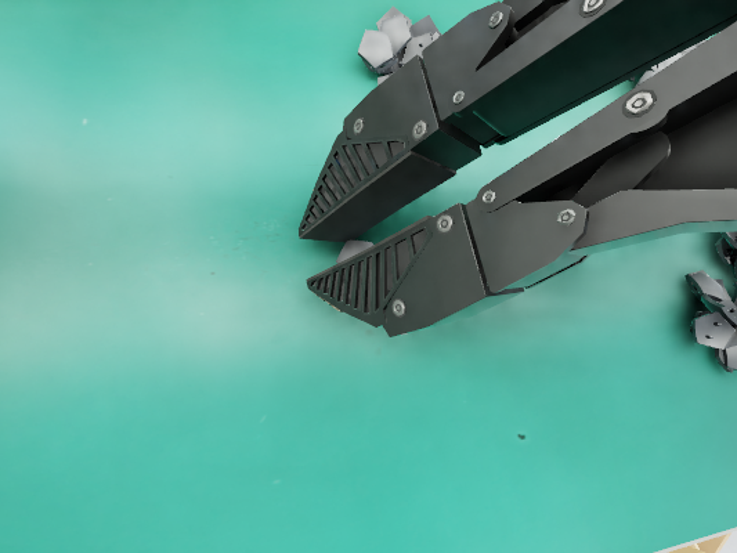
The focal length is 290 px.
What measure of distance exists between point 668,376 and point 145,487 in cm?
25.4

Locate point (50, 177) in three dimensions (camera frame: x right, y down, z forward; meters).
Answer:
(-0.141, -0.044, 0.135)

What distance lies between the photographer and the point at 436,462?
12.7cm

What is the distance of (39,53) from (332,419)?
0.224 meters

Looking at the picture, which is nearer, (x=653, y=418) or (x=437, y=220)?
(x=437, y=220)

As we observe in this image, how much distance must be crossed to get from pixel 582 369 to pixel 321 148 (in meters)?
0.181

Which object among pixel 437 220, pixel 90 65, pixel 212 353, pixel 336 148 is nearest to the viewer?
pixel 437 220

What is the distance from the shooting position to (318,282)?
0.377ft

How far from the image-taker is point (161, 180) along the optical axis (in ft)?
0.460

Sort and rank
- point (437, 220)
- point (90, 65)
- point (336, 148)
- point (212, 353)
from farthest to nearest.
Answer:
point (90, 65)
point (212, 353)
point (336, 148)
point (437, 220)

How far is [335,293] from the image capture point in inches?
4.28

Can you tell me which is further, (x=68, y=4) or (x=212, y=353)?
(x=68, y=4)

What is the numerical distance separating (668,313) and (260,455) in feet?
0.749

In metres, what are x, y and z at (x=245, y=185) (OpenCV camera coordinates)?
(-0.060, -0.045, 0.144)

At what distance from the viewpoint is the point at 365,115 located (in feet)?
0.309

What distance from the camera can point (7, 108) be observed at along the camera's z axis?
139 mm

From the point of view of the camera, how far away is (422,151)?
8.2 cm

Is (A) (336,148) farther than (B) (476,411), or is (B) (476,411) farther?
(B) (476,411)

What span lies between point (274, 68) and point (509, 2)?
0.459 feet

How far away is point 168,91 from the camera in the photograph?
15.1 cm

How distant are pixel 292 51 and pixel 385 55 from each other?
0.175 feet

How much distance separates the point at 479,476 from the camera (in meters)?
0.127

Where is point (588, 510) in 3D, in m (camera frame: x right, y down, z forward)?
(0.104, 0.110, 0.129)
